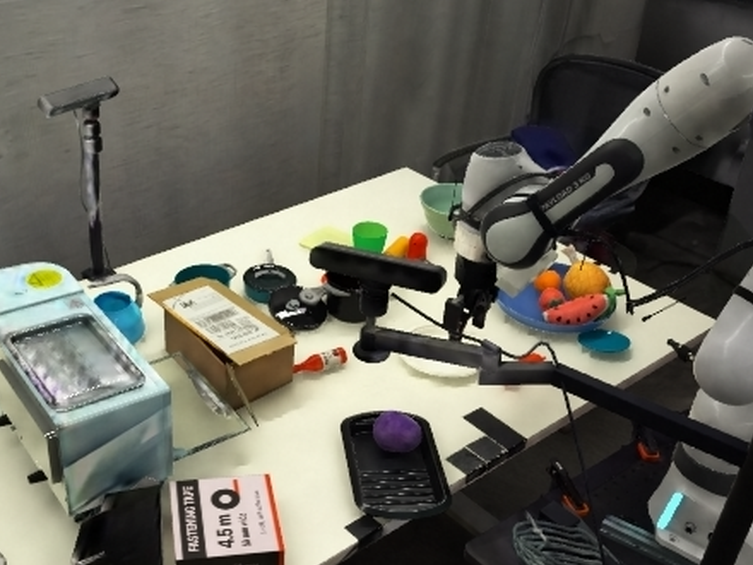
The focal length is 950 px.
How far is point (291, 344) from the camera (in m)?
1.659
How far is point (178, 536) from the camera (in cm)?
136.3
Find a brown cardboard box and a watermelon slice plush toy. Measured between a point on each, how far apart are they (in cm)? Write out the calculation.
Brown cardboard box: pixel (219, 315), depth ≈ 172.0 cm
Watermelon slice plush toy: pixel (586, 310), depth ≈ 187.2 cm
Offset in the image plane ≈ 71.2 cm
Depth offset = 187.2 - 172.0 = 15.2 cm
Straight-line distance = √(offset in the image plane² + depth offset²) = √(71.2² + 15.2²) = 72.8 cm
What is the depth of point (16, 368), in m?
1.438
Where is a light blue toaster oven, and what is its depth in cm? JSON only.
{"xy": [183, 418], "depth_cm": 158.9}
